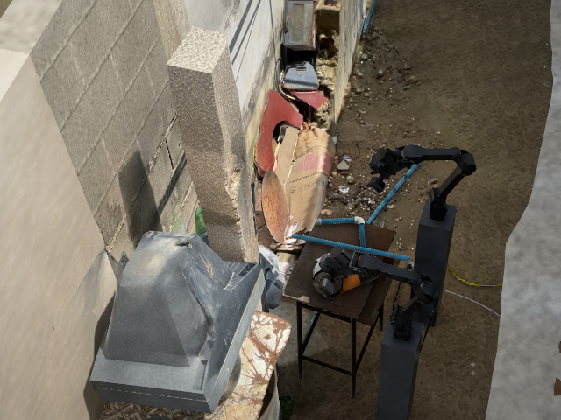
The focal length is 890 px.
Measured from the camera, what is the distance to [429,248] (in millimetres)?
4044

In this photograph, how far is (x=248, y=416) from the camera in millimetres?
3305

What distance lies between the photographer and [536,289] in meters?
1.89

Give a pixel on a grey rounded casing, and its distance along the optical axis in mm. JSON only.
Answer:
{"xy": [300, 75], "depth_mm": 5299}

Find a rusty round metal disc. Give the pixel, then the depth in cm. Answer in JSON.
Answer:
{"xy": [279, 207], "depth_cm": 475.8}

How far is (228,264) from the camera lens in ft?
11.20

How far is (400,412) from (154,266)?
158.4 centimetres

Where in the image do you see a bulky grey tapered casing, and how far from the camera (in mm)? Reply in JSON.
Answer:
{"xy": [183, 301], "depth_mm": 2997}

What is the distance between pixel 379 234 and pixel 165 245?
117.1 centimetres

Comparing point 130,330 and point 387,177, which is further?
point 387,177

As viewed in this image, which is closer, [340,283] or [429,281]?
[429,281]

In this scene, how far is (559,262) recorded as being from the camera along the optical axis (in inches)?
75.97

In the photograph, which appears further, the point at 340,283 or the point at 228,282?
the point at 340,283

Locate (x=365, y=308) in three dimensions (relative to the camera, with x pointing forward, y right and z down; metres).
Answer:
(3.803, 0.360, 0.420)

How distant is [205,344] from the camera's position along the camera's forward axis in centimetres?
307.5

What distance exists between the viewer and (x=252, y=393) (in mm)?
3360

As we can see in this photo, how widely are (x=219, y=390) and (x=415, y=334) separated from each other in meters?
0.92

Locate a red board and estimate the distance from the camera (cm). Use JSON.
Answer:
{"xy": [287, 111], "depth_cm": 521.1}

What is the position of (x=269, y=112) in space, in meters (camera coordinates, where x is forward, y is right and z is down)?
(5.045, -0.062, -0.552)

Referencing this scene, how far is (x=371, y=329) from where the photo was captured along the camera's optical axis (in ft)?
14.06

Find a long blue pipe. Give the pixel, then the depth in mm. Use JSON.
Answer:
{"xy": [401, 257], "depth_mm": 3745}

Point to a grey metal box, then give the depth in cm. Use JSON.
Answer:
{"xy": [294, 39], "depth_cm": 522.3}

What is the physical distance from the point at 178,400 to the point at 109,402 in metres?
0.45
